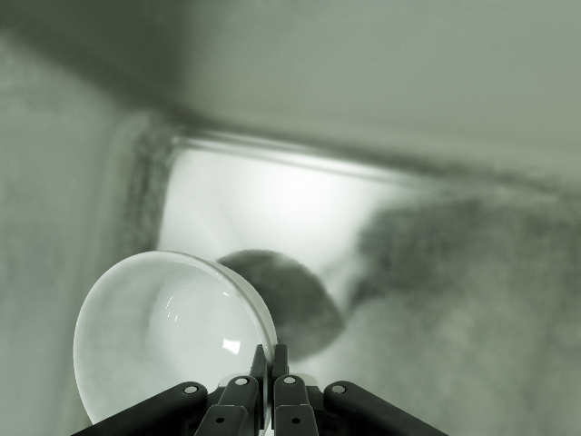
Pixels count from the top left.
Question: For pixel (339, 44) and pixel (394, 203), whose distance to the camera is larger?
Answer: Pixel (394, 203)

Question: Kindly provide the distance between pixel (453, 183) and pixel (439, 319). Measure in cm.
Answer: 8.0cm

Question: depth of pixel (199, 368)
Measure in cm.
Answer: 20.6cm

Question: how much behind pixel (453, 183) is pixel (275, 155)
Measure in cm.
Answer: 3.3cm

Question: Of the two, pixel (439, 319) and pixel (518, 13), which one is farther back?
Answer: Pixel (439, 319)

